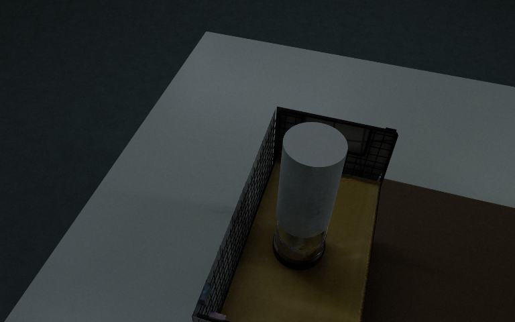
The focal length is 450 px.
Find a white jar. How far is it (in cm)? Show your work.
Location: (286, 249)
Edge pixels: (272, 244), (325, 249)
Size in the image = sqrt((325 - 272)**2 + (249 - 244)**2) = 53 px
Real size ~ 6.4 cm
Depth = focal length * real size / size in the image = 450 * 6.4 / 53 = 54.3 cm
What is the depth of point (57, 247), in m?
0.73
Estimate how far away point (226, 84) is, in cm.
104.2
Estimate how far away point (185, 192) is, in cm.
82.1
